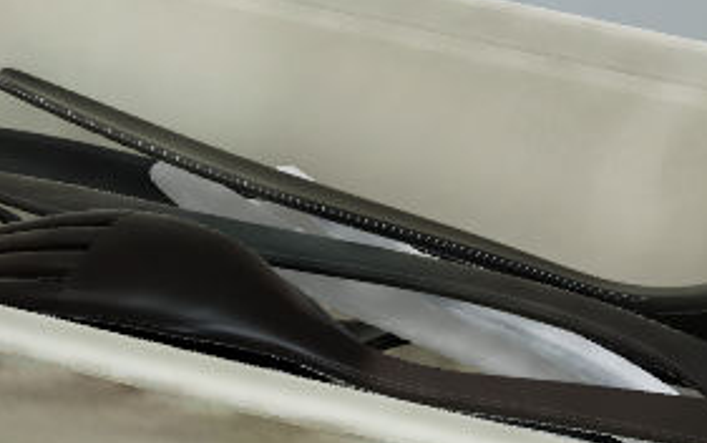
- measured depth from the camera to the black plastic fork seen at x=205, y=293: 16.4 in.
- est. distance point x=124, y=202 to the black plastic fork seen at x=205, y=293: 1.6 in.
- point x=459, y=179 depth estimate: 18.6 in.
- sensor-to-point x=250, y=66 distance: 18.9 in.
